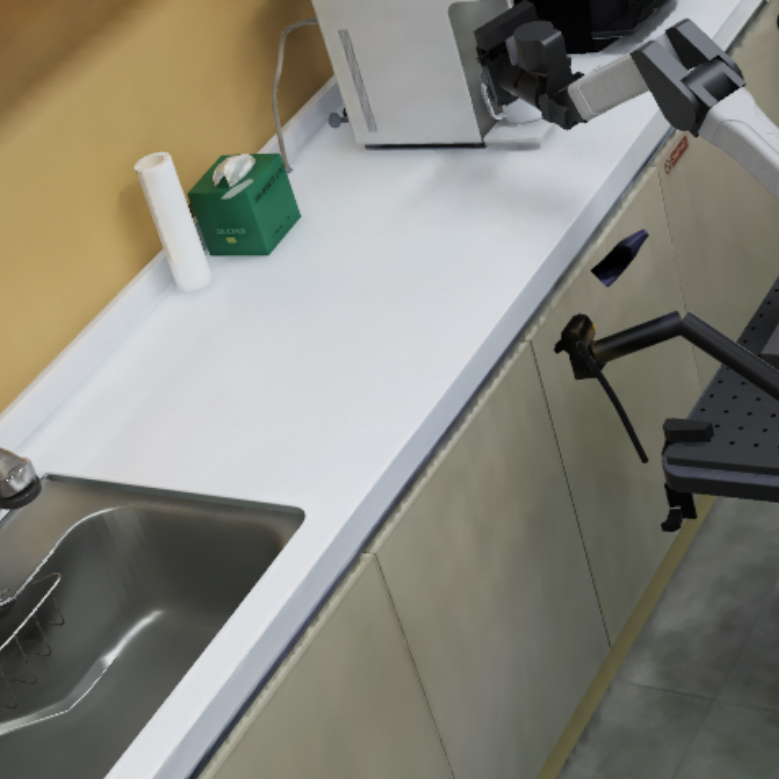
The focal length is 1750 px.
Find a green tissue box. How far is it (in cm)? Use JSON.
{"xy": [246, 187], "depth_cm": 268.5}
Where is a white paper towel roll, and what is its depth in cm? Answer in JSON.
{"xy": [189, 274], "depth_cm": 270.0}
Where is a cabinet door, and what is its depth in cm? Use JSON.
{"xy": [455, 603], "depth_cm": 240.0}
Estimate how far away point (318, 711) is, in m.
2.155
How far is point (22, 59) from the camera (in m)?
2.470
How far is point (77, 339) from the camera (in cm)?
262.1
